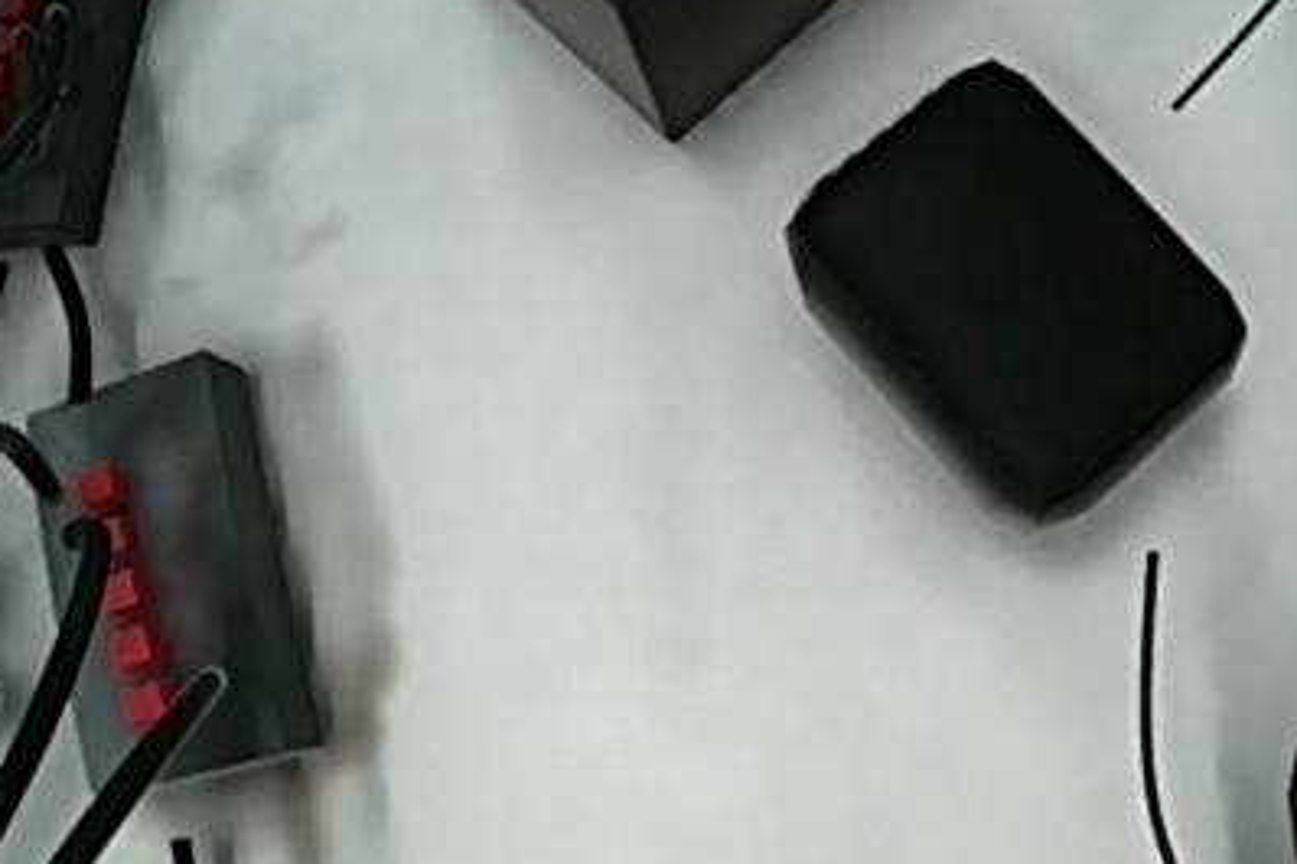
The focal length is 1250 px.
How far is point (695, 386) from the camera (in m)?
0.263
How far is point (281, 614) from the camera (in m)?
0.255
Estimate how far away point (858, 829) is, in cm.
23.9
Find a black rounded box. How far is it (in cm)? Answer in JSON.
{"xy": [904, 246], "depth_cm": 21.4}
